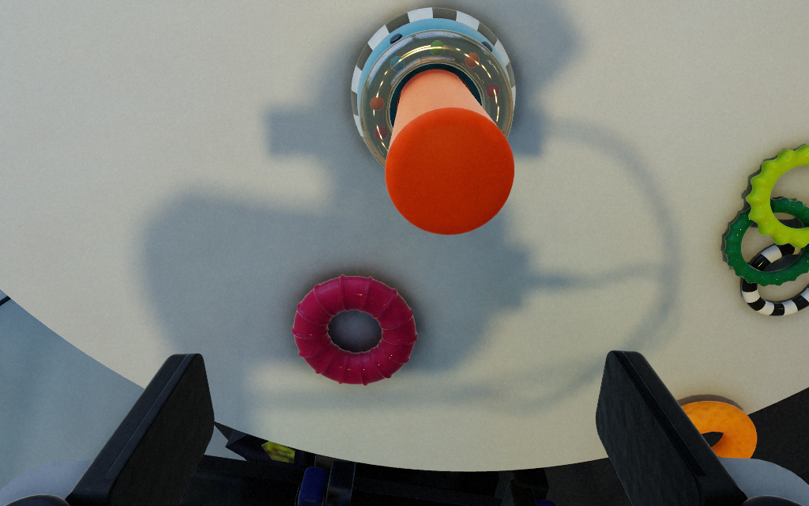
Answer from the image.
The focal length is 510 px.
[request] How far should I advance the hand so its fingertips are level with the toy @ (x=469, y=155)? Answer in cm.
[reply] 5
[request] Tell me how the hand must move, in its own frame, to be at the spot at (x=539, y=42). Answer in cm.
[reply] 8 right, 6 up and 24 forward
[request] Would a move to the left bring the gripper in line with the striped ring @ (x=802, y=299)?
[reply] No
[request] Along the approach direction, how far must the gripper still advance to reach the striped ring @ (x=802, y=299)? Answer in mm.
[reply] 230
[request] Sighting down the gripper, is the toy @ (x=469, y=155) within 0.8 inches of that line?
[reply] No
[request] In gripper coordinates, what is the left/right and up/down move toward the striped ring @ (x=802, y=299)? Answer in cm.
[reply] 30 right and 11 down
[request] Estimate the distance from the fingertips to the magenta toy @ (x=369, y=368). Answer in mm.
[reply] 281
